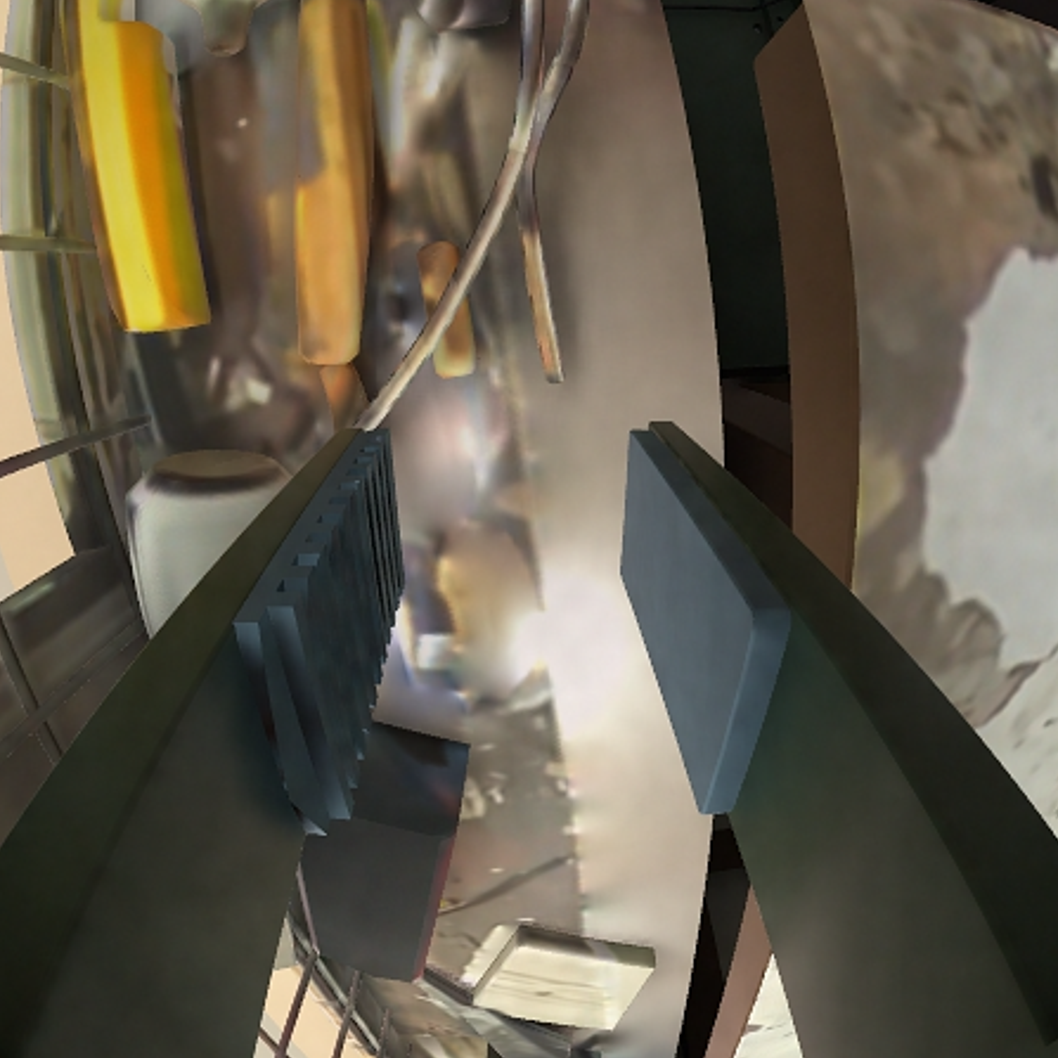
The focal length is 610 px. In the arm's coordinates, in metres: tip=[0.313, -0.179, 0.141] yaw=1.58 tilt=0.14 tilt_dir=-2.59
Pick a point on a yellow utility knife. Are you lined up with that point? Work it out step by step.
Yellow utility knife: pixel (119, 79)
Going straight down, the gripper lands at: (523, 428)
Offset right in the image ≈ -0.095 m
Offset up in the image ≈ 0.100 m
Image right, in the arm's axes = (cos(yaw), sin(yaw)) = (cos(1.58), sin(1.58)) = (-0.009, 1.000)
Image up, in the arm's axes = (-sin(yaw), cos(yaw)) = (-1.000, -0.009)
Move = offset right × image right + offset up × image up = -0.095 × (-0.009, 1.000) + 0.100 × (-1.000, -0.009) = (-0.099, -0.096) m
New position = tip + move = (0.313, -0.179) + (-0.099, -0.096) = (0.214, -0.275) m
Distance to move = √((-0.099)² + (-0.096)²) = 0.138 m
Lined up (within 0.02 m)? 0.138 ≥ 0.02, so no
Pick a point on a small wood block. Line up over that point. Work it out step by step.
Small wood block: pixel (566, 992)
Going straight down, the gripper lands at: (523, 428)
Offset right in the image ≈ 0.018 m
Offset up in the image ≈ -0.239 m
Image right, in the arm's axes = (cos(yaw), sin(yaw)) = (cos(1.58), sin(1.58)) = (-0.009, 1.000)
Image up, in the arm's axes = (-sin(yaw), cos(yaw)) = (-1.000, -0.009)
Move = offset right × image right + offset up × image up = 0.018 × (-0.009, 1.000) + (-0.239) × (-1.000, -0.009) = (0.239, 0.020) m
New position = tip + move = (0.313, -0.179) + (0.239, 0.020) = (0.552, -0.159) m
Distance to move = √(0.239² + 0.020²) = 0.240 m
Lined up to begin with (within 0.02 m)? 0.240 ≥ 0.02, so no
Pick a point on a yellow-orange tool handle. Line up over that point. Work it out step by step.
Yellow-orange tool handle: pixel (327, 306)
Going straight down, the gripper lands at: (523, 428)
Offset right in the image ≈ -0.042 m
Offset up in the image ≈ 0.031 m
Image right, in the arm's axes = (cos(yaw), sin(yaw)) = (cos(1.58), sin(1.58)) = (-0.009, 1.000)
Image up, in the arm's axes = (-sin(yaw), cos(yaw)) = (-1.000, -0.009)
Move = offset right × image right + offset up × image up = -0.042 × (-0.009, 1.000) + 0.031 × (-1.000, -0.009) = (-0.031, -0.042) m
New position = tip + move = (0.313, -0.179) + (-0.031, -0.042) = (0.282, -0.221) m
Distance to move = √((-0.031)² + (-0.042)²) = 0.052 m
Lined up to begin with (within 0.02 m)? 0.052 ≥ 0.02, so no
